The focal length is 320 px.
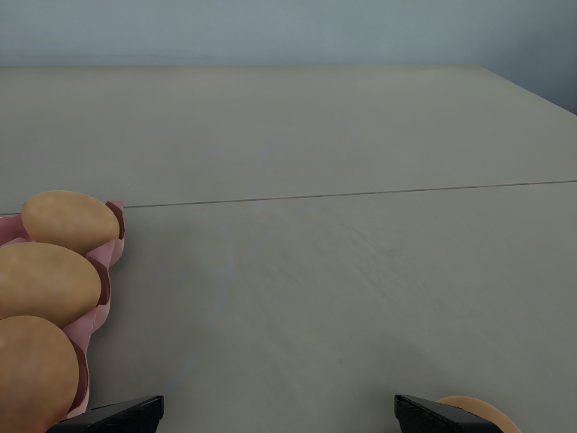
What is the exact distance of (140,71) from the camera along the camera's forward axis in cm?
52.7

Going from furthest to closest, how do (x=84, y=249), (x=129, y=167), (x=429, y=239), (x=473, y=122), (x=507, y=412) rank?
(x=473, y=122)
(x=129, y=167)
(x=429, y=239)
(x=84, y=249)
(x=507, y=412)

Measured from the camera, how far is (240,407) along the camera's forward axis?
0.514 feet

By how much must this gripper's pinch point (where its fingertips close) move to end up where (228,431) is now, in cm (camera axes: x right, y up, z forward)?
(-2.6, -5.0, 6.3)

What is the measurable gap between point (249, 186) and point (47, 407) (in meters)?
0.209

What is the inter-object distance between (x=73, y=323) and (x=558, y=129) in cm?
55.5

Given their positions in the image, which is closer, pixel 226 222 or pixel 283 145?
pixel 226 222

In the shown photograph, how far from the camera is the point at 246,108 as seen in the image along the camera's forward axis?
430mm

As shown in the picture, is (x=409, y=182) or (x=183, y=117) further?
(x=183, y=117)

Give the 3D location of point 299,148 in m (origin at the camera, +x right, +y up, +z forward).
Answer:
(0.012, 0.075, 0.354)

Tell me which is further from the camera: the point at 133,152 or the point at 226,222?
the point at 133,152

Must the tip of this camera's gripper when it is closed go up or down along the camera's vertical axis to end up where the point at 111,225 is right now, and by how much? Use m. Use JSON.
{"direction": "up", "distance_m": 0.044}

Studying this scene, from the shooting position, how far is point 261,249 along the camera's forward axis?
0.237 m

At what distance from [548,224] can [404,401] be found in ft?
0.899

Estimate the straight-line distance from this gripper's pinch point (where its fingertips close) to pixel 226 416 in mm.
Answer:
86

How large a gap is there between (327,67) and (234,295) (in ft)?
1.677

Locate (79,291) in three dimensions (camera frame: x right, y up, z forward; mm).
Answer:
(-99, -35, 153)

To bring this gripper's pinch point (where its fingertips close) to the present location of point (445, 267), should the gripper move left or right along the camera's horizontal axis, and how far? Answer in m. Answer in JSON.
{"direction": "right", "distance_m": 0.115}

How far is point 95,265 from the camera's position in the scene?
179mm

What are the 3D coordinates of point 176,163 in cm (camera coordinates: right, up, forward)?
(-11.2, 5.3, 32.0)

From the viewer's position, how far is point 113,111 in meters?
0.405

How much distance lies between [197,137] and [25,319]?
27.0cm

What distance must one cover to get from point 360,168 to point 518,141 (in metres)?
0.219

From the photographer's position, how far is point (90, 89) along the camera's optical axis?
0.457 m

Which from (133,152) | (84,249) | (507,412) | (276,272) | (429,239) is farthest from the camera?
(133,152)

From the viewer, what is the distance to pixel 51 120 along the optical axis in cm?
37.9

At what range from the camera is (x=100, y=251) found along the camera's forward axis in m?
0.184
